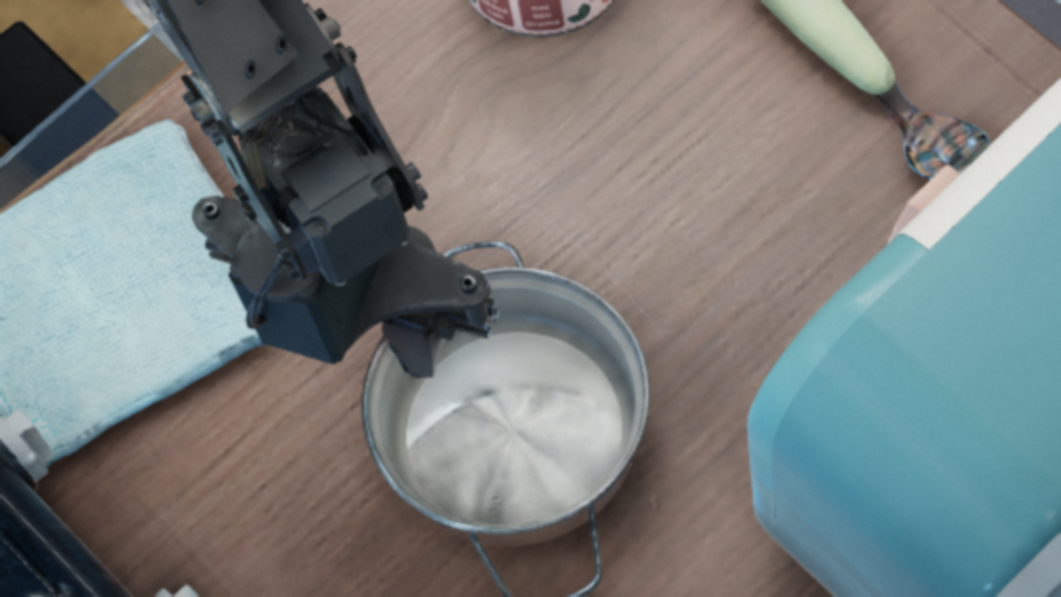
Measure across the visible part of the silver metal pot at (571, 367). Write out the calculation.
True size ≈ 10.0 cm
Opposite edges: (441, 527), (607, 302)
Size in the image = sqrt((607 - 441)^2 + (527 - 302)^2) = 280 px
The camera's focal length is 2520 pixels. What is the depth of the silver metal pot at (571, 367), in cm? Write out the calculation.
Depth = focal length * true size / size in the image = 2520 * 10.0 / 280 = 90.0 cm
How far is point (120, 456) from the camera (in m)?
0.908
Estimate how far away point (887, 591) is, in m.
0.767
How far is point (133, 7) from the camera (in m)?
1.624
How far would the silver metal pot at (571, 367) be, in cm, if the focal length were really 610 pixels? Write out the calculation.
Depth = focal length * true size / size in the image = 610 * 10.0 / 280 = 21.8 cm
